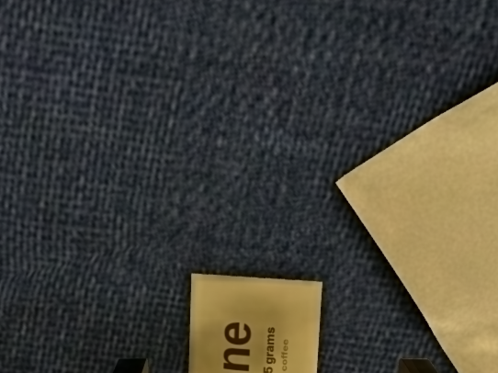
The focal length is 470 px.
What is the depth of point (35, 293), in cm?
16.7
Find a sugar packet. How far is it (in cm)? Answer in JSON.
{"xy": [277, 353], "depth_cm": 16.7}
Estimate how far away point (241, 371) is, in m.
0.169
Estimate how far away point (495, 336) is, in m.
0.168
